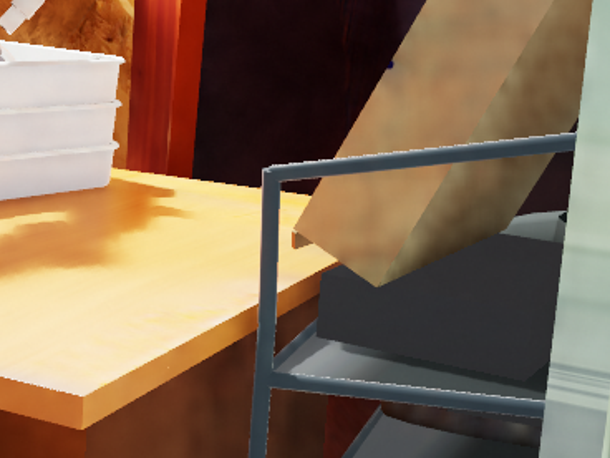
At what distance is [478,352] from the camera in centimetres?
103.2

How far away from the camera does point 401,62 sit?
102.4 centimetres

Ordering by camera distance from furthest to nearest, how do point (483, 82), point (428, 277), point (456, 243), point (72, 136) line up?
point (72, 136) → point (456, 243) → point (428, 277) → point (483, 82)

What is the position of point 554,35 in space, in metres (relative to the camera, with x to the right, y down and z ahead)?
(0.175, -0.136, 1.033)

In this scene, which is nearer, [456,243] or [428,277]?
[428,277]

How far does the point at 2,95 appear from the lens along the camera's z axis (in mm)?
1268

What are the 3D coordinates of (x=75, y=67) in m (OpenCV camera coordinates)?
(-0.214, -0.151, 1.338)

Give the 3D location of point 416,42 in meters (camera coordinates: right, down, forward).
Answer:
(0.078, -0.130, 1.019)

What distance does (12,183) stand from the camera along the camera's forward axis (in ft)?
4.243

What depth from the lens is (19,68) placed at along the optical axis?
128.2cm

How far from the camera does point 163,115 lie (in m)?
1.593

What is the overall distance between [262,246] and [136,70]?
739 millimetres

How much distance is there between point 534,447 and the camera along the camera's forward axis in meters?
1.390

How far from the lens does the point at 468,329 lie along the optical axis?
1033mm

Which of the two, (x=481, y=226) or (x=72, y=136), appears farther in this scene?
(x=72, y=136)

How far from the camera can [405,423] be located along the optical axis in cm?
142.6

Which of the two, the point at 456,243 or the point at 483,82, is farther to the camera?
the point at 456,243

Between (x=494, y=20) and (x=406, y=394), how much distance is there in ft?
0.856

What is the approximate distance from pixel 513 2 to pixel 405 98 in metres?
0.099

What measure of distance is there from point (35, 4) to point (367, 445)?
0.506 m

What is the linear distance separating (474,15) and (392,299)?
21.1 cm

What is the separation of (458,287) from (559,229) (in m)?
0.296

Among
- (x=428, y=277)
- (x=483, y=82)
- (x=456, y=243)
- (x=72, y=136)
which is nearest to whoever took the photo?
(x=483, y=82)
